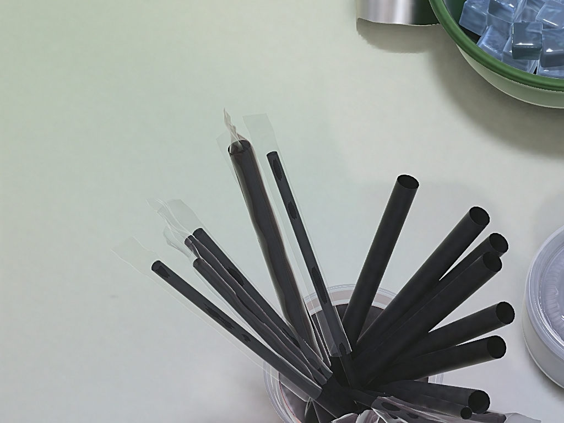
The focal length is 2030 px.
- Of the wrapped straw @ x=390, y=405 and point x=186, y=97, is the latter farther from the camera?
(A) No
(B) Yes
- B
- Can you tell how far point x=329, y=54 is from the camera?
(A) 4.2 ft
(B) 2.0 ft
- A
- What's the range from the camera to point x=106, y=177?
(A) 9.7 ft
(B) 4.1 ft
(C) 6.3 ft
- B
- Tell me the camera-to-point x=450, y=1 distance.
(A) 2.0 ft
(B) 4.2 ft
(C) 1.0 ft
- B
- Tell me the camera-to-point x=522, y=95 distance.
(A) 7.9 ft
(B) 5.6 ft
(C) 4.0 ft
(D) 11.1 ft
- C
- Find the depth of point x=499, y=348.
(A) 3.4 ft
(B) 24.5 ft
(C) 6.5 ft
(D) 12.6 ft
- A
